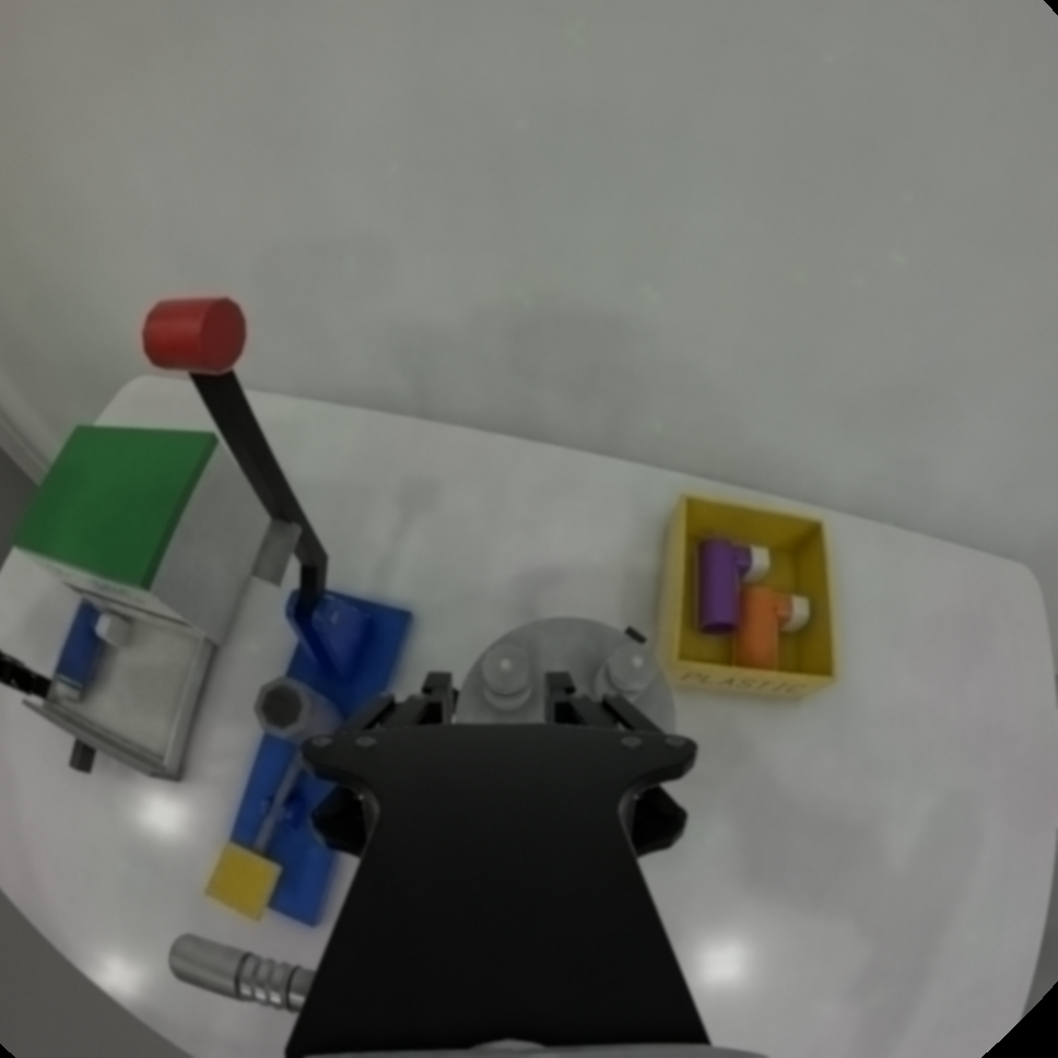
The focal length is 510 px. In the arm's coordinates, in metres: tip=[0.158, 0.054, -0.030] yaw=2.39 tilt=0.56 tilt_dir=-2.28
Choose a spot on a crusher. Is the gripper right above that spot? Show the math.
Crusher: pixel (273, 856)
Where the gripper would land: (502, 720)
Offset right in the picture ≈ -0.153 m
Offset up in the picture ≈ -0.091 m
Picture right, in the arm's axes = (cos(yaw), sin(yaw)) = (cos(2.39), sin(2.39)) = (-0.731, 0.683)
Picture up, in the arm's axes = (-sin(yaw), cos(yaw)) = (-0.683, -0.731)
Move = offset right × picture right + offset up × picture up = -0.153 × (-0.731, 0.683) + (-0.091) × (-0.683, -0.731) = (0.174, -0.038) m
New position = tip + move = (0.158, 0.054) + (0.174, -0.038) = (0.332, 0.016) m
Distance to move = √(0.174² + (-0.038)²) = 0.178 m
Lined up (within 0.02 m)? 0.178 ≥ 0.02, so no
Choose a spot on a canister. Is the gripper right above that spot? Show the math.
Canister: pixel (631, 678)
Where the gripper would land: (502, 720)
Offset right in the picture ≈ 0.052 m
Offset up in the picture ≈ 0.009 m
Picture right, in the arm's axes = (cos(yaw), sin(yaw)) = (cos(2.39), sin(2.39)) = (-0.731, 0.683)
Picture up, in the arm's axes = (-sin(yaw), cos(yaw)) = (-0.683, -0.731)
Move = offset right × picture right + offset up × picture up = 0.052 × (-0.731, 0.683) + 0.009 × (-0.683, -0.731) = (-0.044, 0.029) m
New position = tip + move = (0.158, 0.054) + (-0.044, 0.029) = (0.114, 0.083) m
Distance to move = √((-0.044)² + 0.029²) = 0.053 m
Lined up (within 0.02 m)? 0.053 ≥ 0.02, so no
